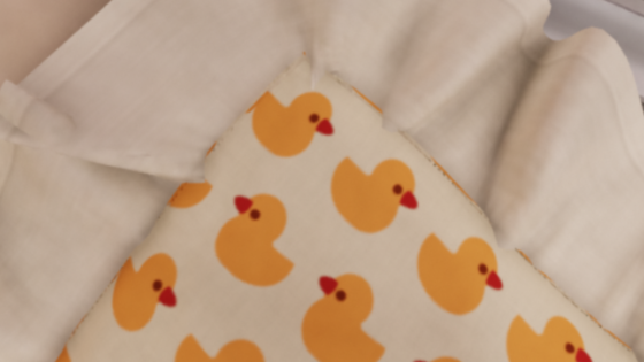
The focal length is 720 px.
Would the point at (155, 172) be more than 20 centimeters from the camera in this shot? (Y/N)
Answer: N
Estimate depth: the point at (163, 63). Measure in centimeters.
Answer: Around 13.8 centimeters.
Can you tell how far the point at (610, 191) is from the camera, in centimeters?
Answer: 14.5 centimeters, roughly.
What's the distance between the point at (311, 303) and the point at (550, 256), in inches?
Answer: They're about 1.9 inches apart.
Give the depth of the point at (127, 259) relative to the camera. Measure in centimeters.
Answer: The point at (127, 259) sits about 14.2 centimeters away.
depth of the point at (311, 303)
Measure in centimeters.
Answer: I'd say 12.9 centimeters.
